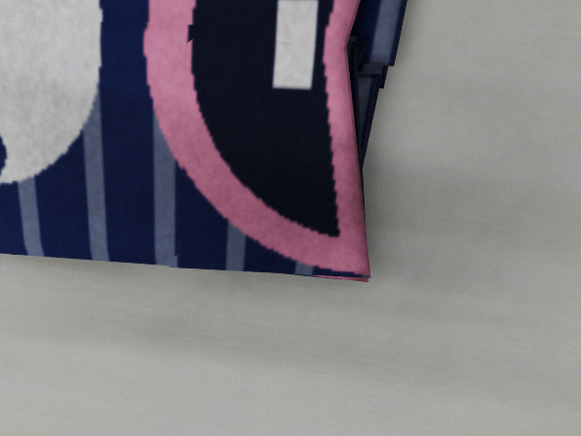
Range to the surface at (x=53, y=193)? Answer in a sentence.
The distance from the camera to the surface at (x=53, y=193) is 206 millimetres.
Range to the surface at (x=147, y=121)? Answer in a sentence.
The distance from the camera to the surface at (x=147, y=121) is 197 millimetres.
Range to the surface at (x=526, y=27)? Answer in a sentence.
The distance from the camera to the surface at (x=526, y=27) is 221 millimetres.
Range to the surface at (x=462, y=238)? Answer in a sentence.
The distance from the camera to the surface at (x=462, y=238) is 248 millimetres.
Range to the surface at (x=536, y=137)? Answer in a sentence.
The distance from the camera to the surface at (x=536, y=137) is 235 millimetres.
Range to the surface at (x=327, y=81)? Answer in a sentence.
The distance from the camera to the surface at (x=327, y=81) is 197 millimetres.
